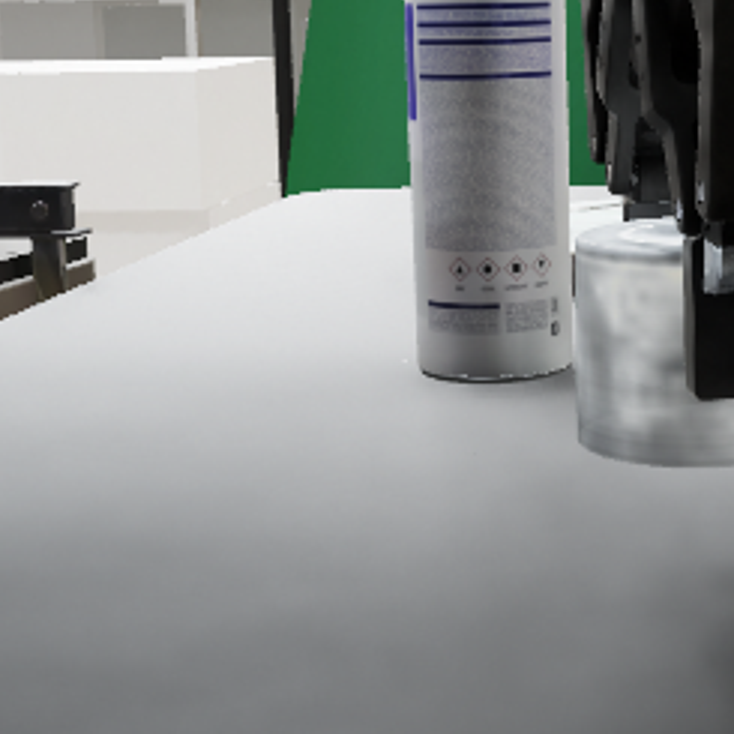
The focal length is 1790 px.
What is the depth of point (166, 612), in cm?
43.0
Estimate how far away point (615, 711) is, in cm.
36.6
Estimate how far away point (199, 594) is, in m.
0.442
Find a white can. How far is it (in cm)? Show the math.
Location: (513, 238)
Edge pixels: (410, 132), (569, 126)
Apparent size = sqrt((569 - 410)^2 + (132 - 126)^2) = 159 px
Physical size: about 5.9 cm
Depth = focal length * physical size / apparent size = 1790 * 5.9 / 159 = 66.4 cm
